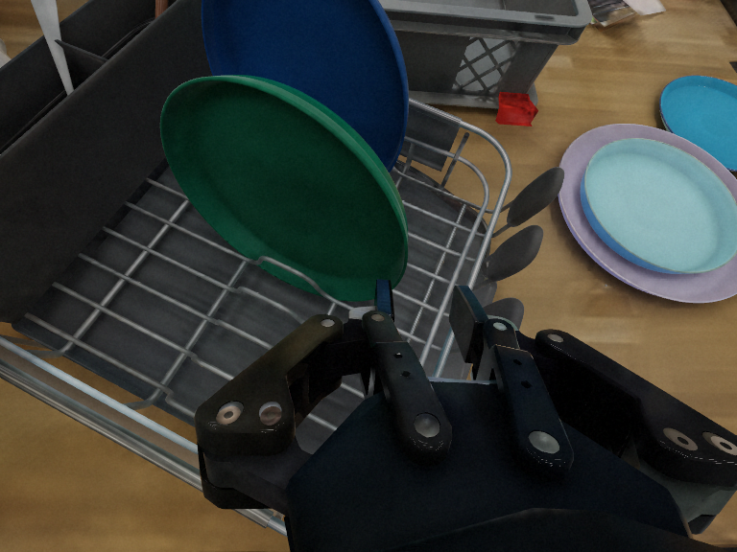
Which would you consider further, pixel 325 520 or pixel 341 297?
pixel 341 297

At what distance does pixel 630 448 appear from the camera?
0.090 meters

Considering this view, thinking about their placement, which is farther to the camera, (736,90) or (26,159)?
(736,90)

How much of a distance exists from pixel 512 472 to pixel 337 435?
0.130 feet

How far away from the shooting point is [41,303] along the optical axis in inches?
10.96

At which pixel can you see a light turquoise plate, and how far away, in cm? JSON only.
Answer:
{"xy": [633, 194], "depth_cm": 41.2}

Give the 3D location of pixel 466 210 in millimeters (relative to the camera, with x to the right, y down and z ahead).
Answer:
(107, -71, 359)

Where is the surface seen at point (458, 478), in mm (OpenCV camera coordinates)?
(19, 42, 68)

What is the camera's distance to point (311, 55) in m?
0.250

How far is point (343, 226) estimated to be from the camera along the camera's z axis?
238 millimetres

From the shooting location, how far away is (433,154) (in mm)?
329

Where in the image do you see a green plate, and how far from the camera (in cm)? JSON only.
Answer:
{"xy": [296, 174], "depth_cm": 21.6}

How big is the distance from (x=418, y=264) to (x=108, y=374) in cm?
28.3

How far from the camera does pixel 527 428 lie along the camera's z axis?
0.245ft

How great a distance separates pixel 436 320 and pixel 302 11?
0.240 meters

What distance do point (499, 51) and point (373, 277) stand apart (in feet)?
1.489

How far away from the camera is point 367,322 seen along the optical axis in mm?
120

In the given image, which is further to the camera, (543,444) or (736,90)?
(736,90)

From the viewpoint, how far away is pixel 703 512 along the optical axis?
0.081 metres
